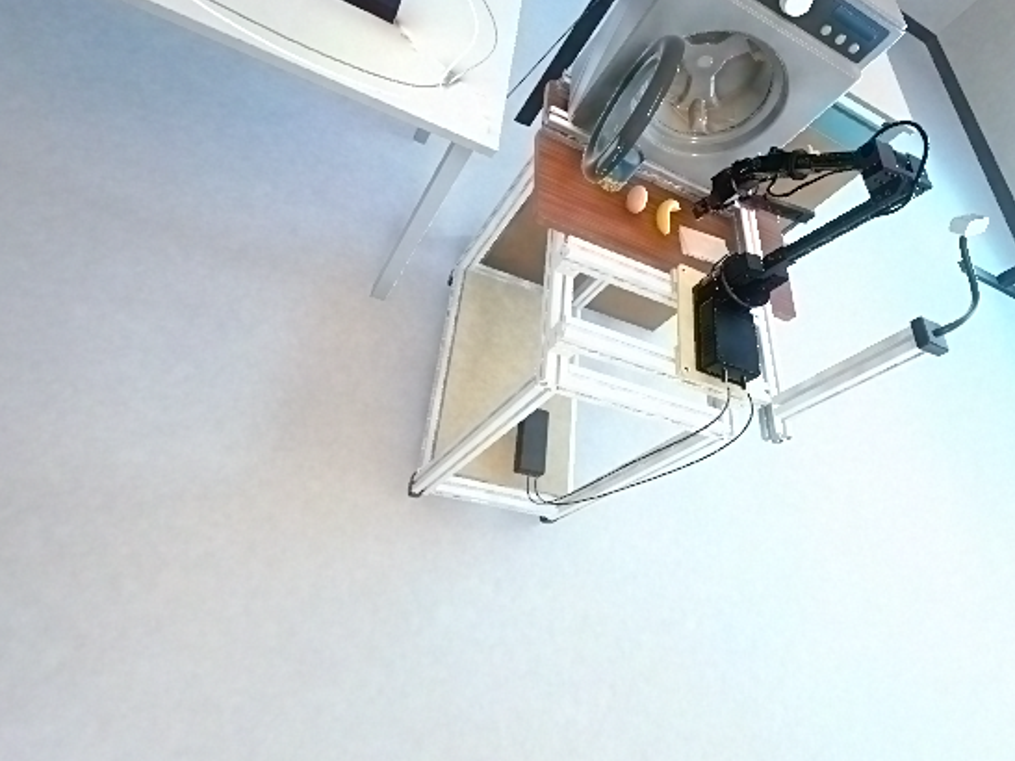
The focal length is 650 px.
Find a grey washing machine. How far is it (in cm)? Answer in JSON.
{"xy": [828, 51], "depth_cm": 108.3}
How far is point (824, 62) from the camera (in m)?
1.082
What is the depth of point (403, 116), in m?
1.165
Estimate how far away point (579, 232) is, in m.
1.138
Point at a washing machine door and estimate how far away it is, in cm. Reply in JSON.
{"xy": [609, 147], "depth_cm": 92.7}
